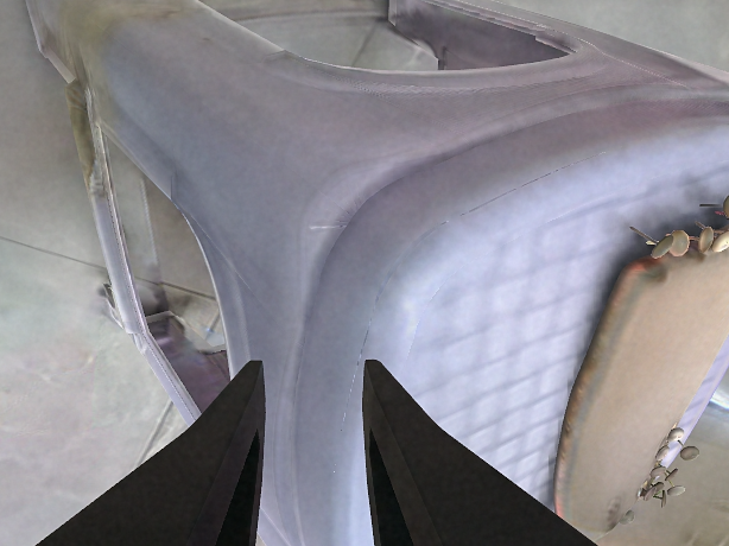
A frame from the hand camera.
| sideways alignment to the beige tapered slab at [683, 281] | Right: 150 mm. |
| left-right and up-down from the gripper axis to point [708, 103] | Right: 195 mm and up: 17 mm. |
| the beige tapered slab at [683, 281] forward distance from tips along the tool axis | 96 mm. |
